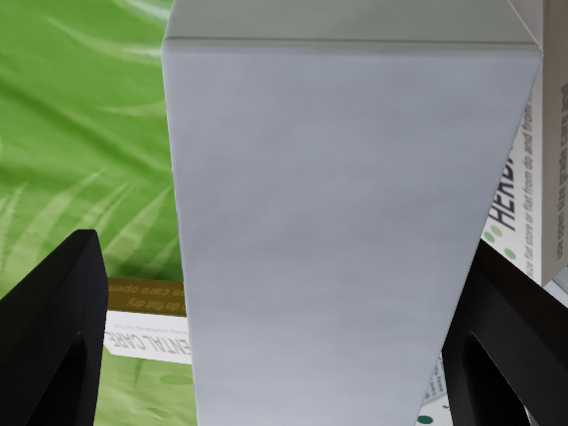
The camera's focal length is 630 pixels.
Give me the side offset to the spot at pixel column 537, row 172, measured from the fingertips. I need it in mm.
Right by 49 millimeters.
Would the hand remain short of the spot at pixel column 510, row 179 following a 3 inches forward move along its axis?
No.
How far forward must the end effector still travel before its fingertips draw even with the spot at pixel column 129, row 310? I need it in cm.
6.0 centimeters.
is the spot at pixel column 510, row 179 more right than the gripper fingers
Yes.
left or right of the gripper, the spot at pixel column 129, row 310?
Left.
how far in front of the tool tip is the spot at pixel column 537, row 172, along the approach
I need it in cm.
2.1 centimeters.
